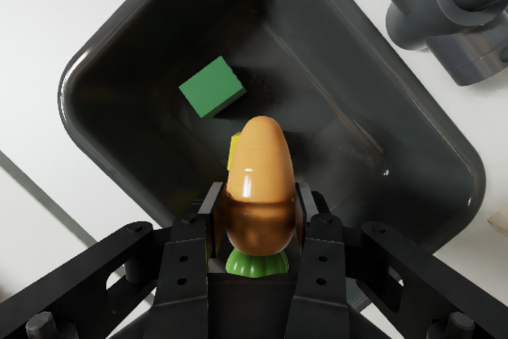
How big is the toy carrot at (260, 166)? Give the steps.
Actual size ≈ 4.3 cm
Opposite edges: (260, 116), (260, 203)
Size in the image = 203 - 116 = 87 px
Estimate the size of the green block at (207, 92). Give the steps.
Actual size ≈ 3.7 cm
Opposite edges: (191, 104), (234, 73)
Size in the image = √((234 - 191)² + (104 - 73)²) = 53 px
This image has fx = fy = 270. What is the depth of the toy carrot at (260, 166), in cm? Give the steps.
Depth = focal length × actual size / size in the image = 270 × 4.3 / 87 = 13.3 cm
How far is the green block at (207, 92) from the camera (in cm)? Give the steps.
Depth = focal length × actual size / size in the image = 270 × 3.7 / 53 = 18.8 cm
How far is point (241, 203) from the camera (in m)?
0.14
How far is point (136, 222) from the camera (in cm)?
10.2
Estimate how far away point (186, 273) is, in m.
0.07
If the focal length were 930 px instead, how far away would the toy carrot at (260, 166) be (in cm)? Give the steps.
Depth = focal length × actual size / size in the image = 930 × 4.3 / 87 = 46.0 cm
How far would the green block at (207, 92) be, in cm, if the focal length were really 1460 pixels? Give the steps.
Depth = focal length × actual size / size in the image = 1460 × 3.7 / 53 = 101.9 cm
